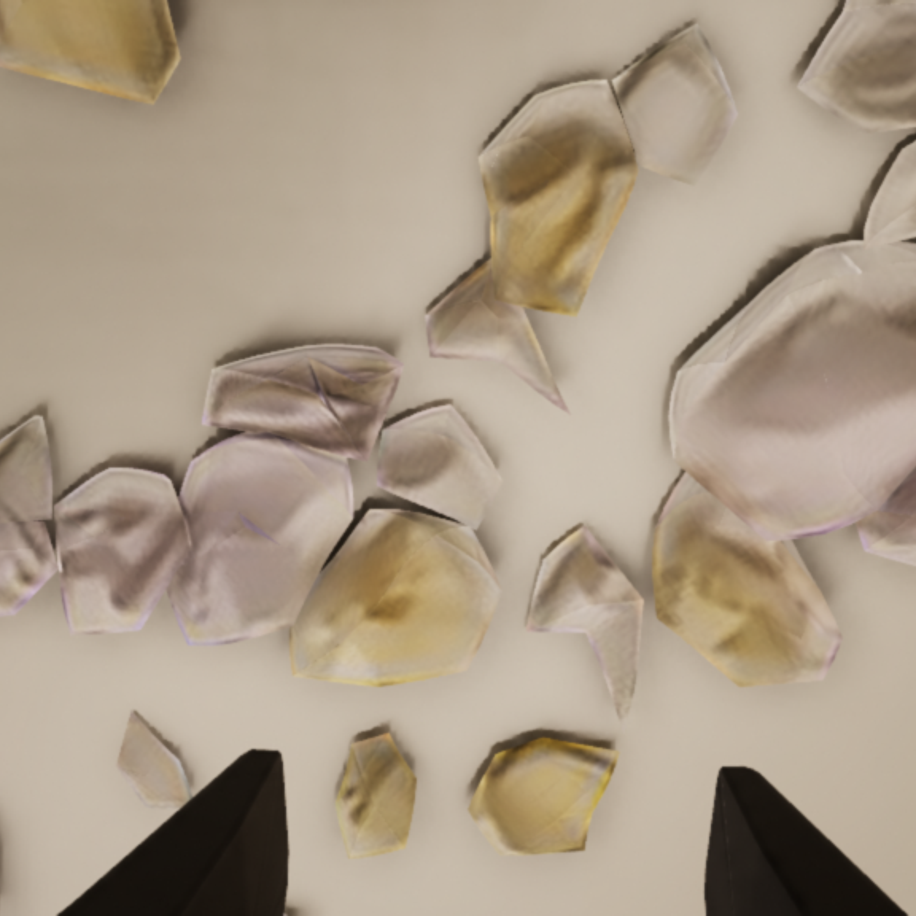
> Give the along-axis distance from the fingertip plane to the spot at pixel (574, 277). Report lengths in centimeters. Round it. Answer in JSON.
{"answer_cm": 10}
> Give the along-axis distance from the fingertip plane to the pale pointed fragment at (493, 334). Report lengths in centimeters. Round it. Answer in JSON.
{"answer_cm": 11}
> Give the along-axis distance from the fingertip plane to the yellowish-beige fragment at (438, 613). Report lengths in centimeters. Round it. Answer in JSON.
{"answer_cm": 10}
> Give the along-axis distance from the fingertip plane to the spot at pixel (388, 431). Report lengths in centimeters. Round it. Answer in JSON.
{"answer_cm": 11}
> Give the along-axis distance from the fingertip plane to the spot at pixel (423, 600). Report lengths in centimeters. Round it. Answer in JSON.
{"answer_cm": 10}
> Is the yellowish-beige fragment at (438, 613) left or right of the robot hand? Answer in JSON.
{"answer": "left"}
